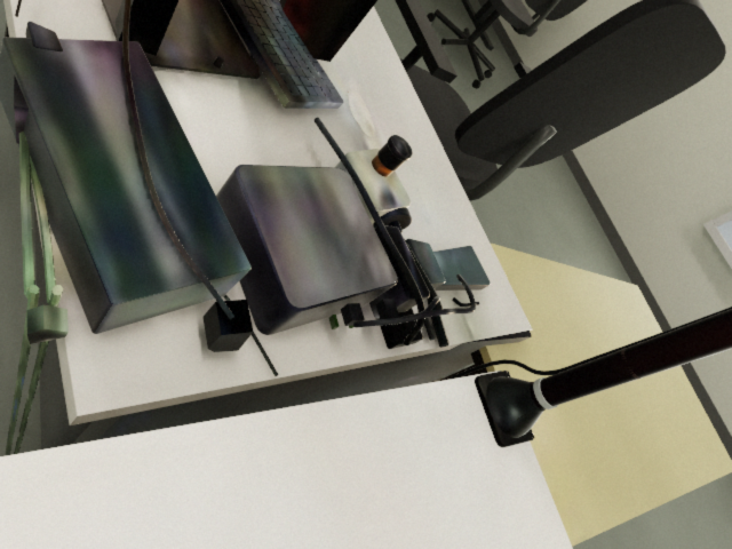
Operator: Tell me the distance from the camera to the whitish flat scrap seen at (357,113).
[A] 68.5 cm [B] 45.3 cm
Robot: [A] 68.5 cm
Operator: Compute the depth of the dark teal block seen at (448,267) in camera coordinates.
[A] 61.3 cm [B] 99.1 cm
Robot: [A] 61.3 cm
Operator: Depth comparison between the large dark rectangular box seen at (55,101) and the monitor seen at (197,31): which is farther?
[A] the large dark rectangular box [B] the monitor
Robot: [B] the monitor
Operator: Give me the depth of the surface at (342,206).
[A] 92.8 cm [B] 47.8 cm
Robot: [B] 47.8 cm
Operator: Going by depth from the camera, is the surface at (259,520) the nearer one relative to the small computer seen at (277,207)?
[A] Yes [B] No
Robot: [A] Yes
